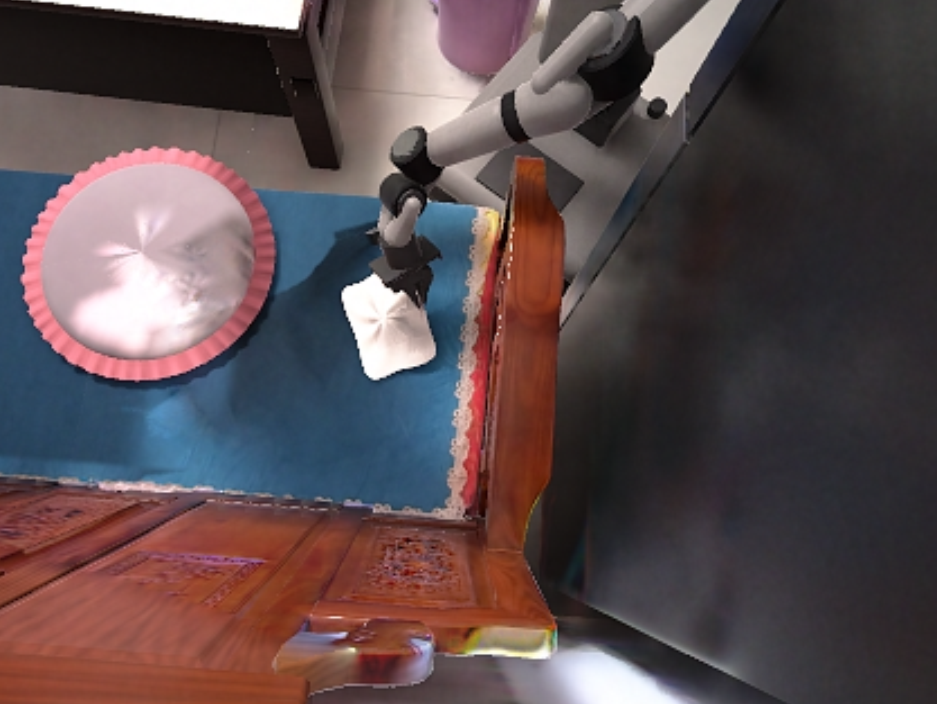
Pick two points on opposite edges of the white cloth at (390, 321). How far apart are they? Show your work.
Actual span ~ 13.1 cm
Opposite edges: (355, 333), (424, 311)
Apparent span = sqrt((424 - 355)**2 + (333 - 311)**2) = 72 px
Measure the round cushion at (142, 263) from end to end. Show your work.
Actual span ~ 43.6 cm
Opposite edges: (22, 263), (273, 263)
Apparent span = 273 - 22 = 251 px
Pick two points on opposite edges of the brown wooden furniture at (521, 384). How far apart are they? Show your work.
Actual span ~ 55.2 cm
Opposite edges: (511, 550), (535, 157)
Apparent span = sqrt((535 - 511)**2 + (550 - 157)**2) = 394 px
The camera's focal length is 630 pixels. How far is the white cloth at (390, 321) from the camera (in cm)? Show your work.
Depth = focal length * actual span / apparent span = 630 * 13.1 / 72 = 114.6 cm
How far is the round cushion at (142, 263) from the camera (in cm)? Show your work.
Depth = focal length * actual span / apparent span = 630 * 43.6 / 251 = 109.4 cm
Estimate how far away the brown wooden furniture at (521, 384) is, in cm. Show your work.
Depth = focal length * actual span / apparent span = 630 * 55.2 / 394 = 88.3 cm
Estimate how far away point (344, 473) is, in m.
1.043
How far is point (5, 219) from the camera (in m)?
1.137
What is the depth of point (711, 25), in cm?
175.1
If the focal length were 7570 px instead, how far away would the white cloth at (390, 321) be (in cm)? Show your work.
Depth = focal length * actual span / apparent span = 7570 * 13.1 / 72 = 1377.3 cm
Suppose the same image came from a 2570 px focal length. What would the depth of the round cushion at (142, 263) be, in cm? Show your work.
Depth = focal length * actual span / apparent span = 2570 * 43.6 / 251 = 446.4 cm
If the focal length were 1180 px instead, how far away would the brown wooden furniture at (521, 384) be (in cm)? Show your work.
Depth = focal length * actual span / apparent span = 1180 * 55.2 / 394 = 165.3 cm
